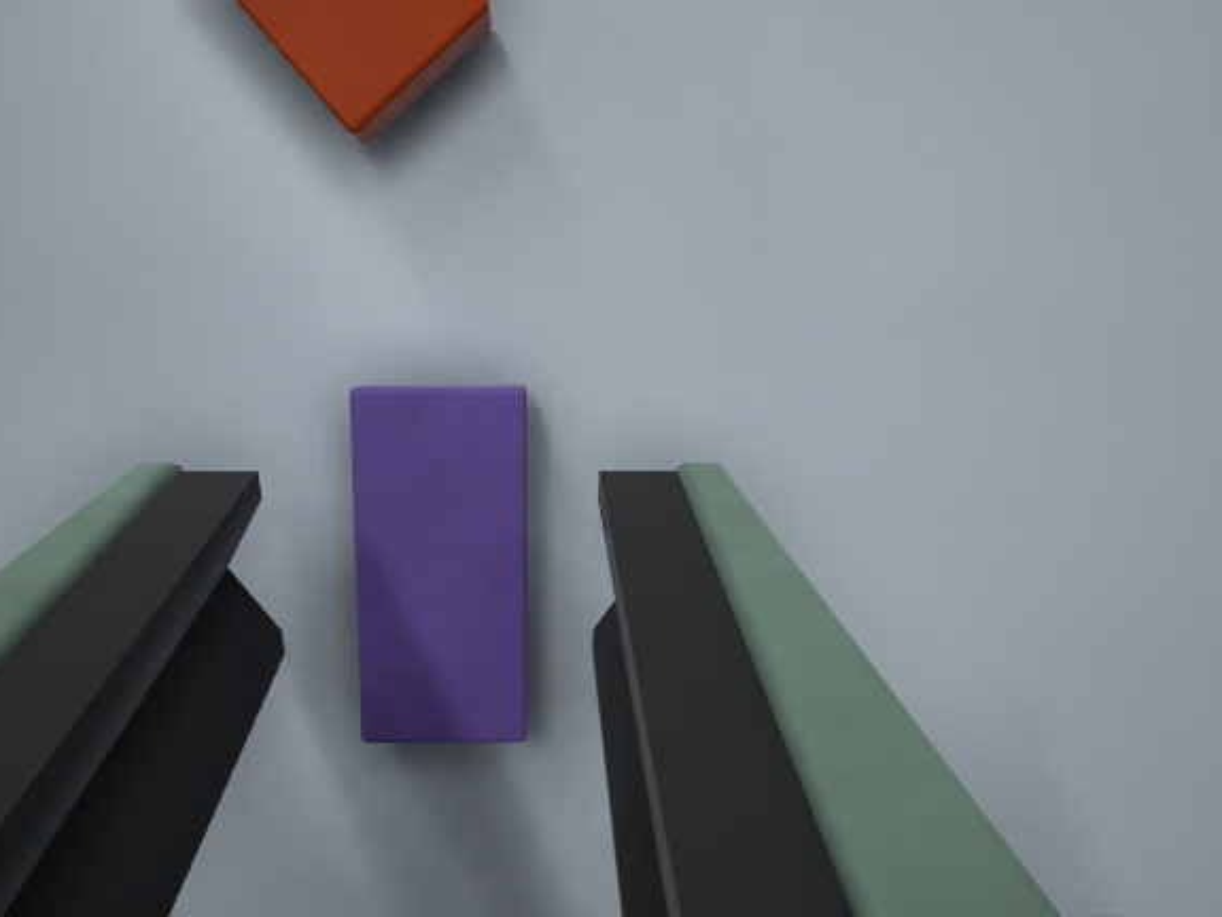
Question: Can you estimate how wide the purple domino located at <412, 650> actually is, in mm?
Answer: 20 millimeters

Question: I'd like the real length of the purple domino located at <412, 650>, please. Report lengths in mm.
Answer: 44 millimeters

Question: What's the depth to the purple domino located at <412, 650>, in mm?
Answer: 99 millimeters

